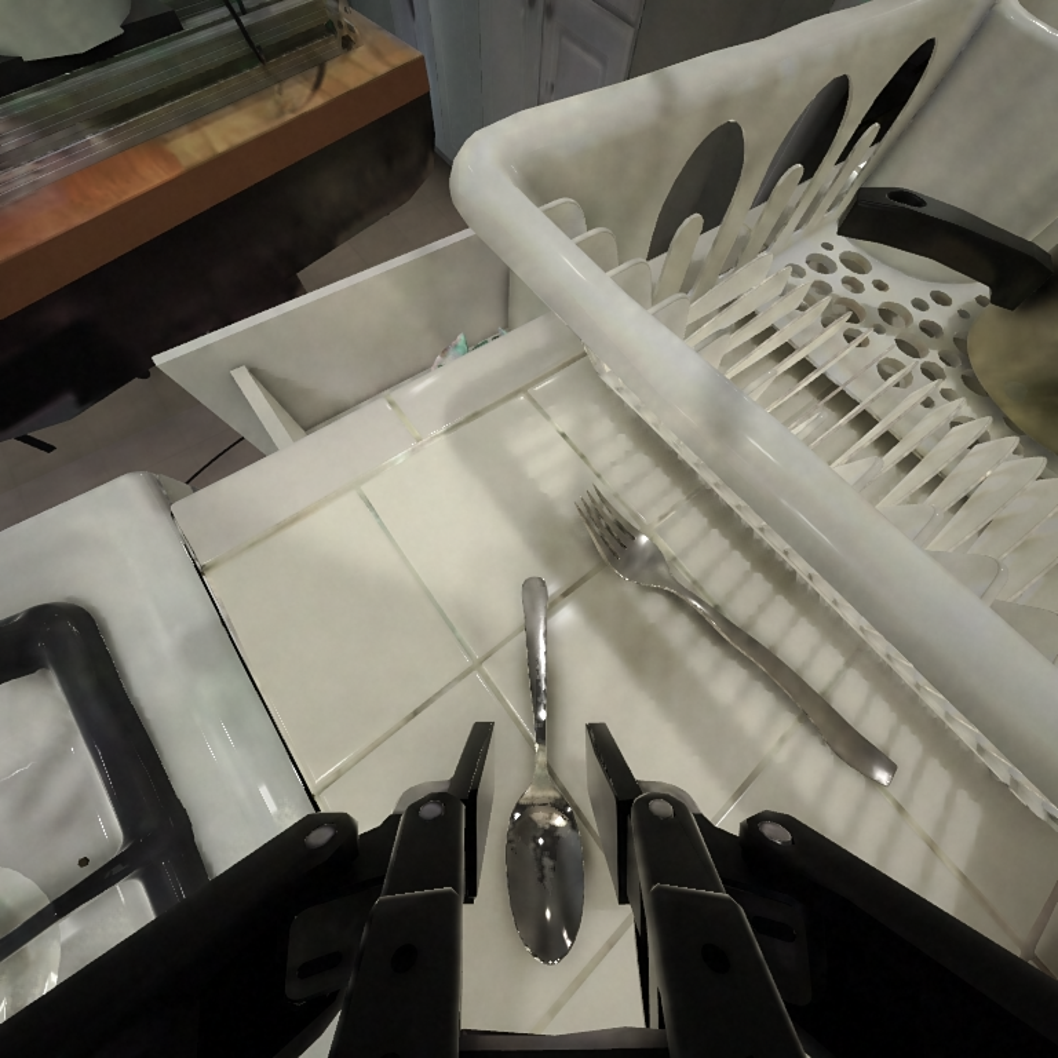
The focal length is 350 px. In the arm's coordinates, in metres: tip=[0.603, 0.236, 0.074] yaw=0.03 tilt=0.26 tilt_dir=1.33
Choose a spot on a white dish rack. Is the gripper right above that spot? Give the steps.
White dish rack: at (982, 83)
Where the gripper would land: (529, 724)
Error right in the picture ≈ 0.247 m
Error up in the picture ≈ 0.330 m
Picture right, in the arm's axes = (cos(yaw), sin(yaw)) = (cos(0.03), sin(0.03)) = (1.000, 0.030)
Picture up, in the arm's axes = (-sin(yaw), cos(yaw)) = (-0.030, 1.000)
Move = error right × picture right + error up × picture up = 0.247 × (1.000, 0.030) + 0.330 × (-0.030, 1.000) = (0.237, 0.337) m
Goal = tip + move = (0.603, 0.236) + (0.237, 0.337) = (0.840, 0.573) m
Length of the move = √(0.237² + 0.337²) = 0.412 m
Lined up (within 0.02 m)? 0.412 ≥ 0.02, so no
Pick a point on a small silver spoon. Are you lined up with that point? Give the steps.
Small silver spoon: at (543, 886)
Where the gripper would land: (529, 724)
Error right in the picture ≈ 0.004 m
Error up in the picture ≈ -0.051 m
Picture right, in the arm's axes = (cos(yaw), sin(yaw)) = (cos(0.03), sin(0.03)) = (1.000, 0.030)
Picture up, in the arm's axes = (-sin(yaw), cos(yaw)) = (-0.030, 1.000)
Move = error right × picture right + error up × picture up = 0.004 × (1.000, 0.030) + (-0.051) × (-0.030, 1.000) = (0.006, -0.051) m
Goal = tip + move = (0.603, 0.236) + (0.006, -0.051) = (0.609, 0.185) m
Length of the move = √(0.006² + (-0.051)²) = 0.051 m
Lined up (within 0.02 m)? 0.051 ≥ 0.02, so no
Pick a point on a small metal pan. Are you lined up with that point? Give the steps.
Small metal pan: at (909, 222)
Where the gripper would land: (529, 724)
Error right in the picture ≈ 0.196 m
Error up in the picture ≈ 0.245 m
Picture right, in the arm's axes = (cos(yaw), sin(yaw)) = (cos(0.03), sin(0.03)) = (1.000, 0.030)
Picture up, in the arm's axes = (-sin(yaw), cos(yaw)) = (-0.030, 1.000)
Move = error right × picture right + error up × picture up = 0.196 × (1.000, 0.030) + 0.245 × (-0.030, 1.000) = (0.189, 0.251) m
Goal = tip + move = (0.603, 0.236) + (0.189, 0.251) = (0.792, 0.487) m
Length of the move = √(0.189² + 0.251²) = 0.314 m
Lined up (within 0.02 m)? 0.314 ≥ 0.02, so no
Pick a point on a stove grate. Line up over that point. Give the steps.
Stove grate: at (117, 754)
Where the gripper would land: (529, 724)
Error right in the picture ≈ -0.163 m
Error up in the picture ≈ -0.007 m
Picture right, in the arm's axes = (cos(yaw), sin(yaw)) = (cos(0.03), sin(0.03)) = (1.000, 0.030)
Picture up, in the arm's axes = (-sin(yaw), cos(yaw)) = (-0.030, 1.000)
Move = error right × picture right + error up × picture up = -0.163 × (1.000, 0.030) + (-0.007) × (-0.030, 1.000) = (-0.163, -0.012) m
Goal = tip + move = (0.603, 0.236) + (-0.163, -0.012) = (0.440, 0.224) m
Length of the move = √((-0.163)² + (-0.012)²) = 0.163 m
Lined up before the move (within 0.02 m)? 0.163 ≥ 0.02, so no
